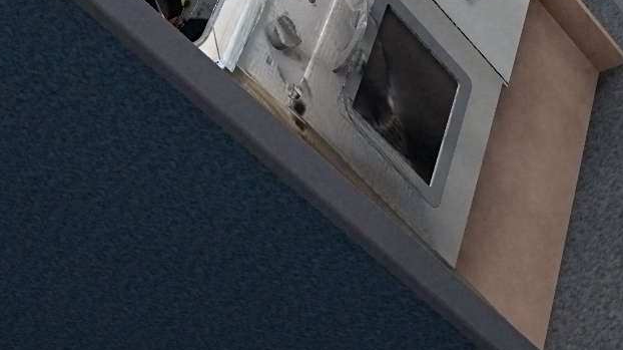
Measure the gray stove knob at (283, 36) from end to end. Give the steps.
Physical size ~ 3.6 cm
Edge pixels: (275, 19), (289, 47)
Apparent size = sqrt((289 - 275)**2 + (47 - 19)**2) = 31 px
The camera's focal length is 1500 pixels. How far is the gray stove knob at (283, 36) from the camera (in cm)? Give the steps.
Depth = focal length * physical size / apparent size = 1500 * 3.6 / 31 = 174.2 cm
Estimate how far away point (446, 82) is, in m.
1.945
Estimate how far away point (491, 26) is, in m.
2.070
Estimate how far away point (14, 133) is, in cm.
148.5
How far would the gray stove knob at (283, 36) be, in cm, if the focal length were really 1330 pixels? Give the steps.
Depth = focal length * physical size / apparent size = 1330 * 3.6 / 31 = 154.5 cm
